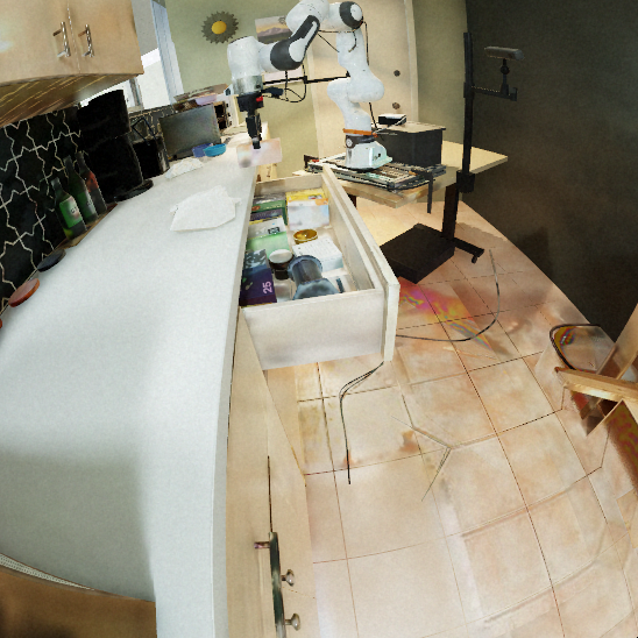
[INFO] distance from camera to the tea box at (273, 146) (cm): 82.5
[INFO] depth of the spot at (341, 596) (cm): 75.2
[INFO] the spot at (394, 225) / the black coffee machine at (99, 142) distance (cm): 225.7
[INFO] the spot at (595, 161) camera depth (cm): 115.7
[INFO] more distant of the black coffee machine at (99, 142) / the spot at (419, 142): spot at (419, 142)
[INFO] 3D distance between the spot at (264, 332) and the tea box at (273, 146) (cm): 59.4
[INFO] the spot at (57, 408) ↔ the spot at (595, 161) distance (cm): 233.7
